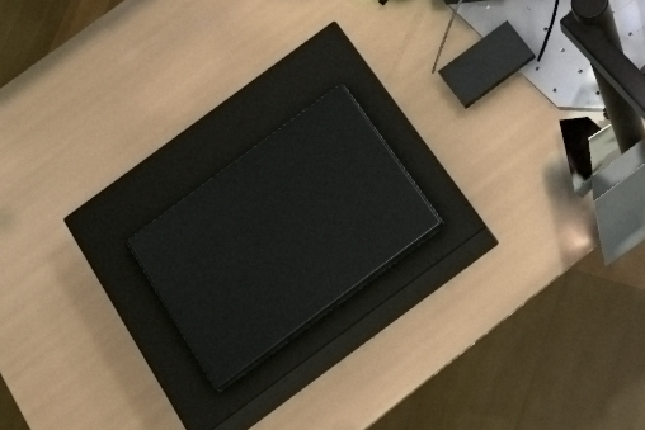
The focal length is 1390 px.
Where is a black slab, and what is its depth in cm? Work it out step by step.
Pixel: (221, 254)
Opposite edges: (171, 317), (393, 154)
Size in the image = √((393 - 171)² + (317 - 154)²) = 275 px
True size ≈ 34.0 cm
Distance = focal length × true size / size in the image = 1390 × 34.0 / 275 = 171.9 cm
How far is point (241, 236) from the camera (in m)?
1.729
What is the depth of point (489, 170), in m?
1.805
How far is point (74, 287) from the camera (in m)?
1.876
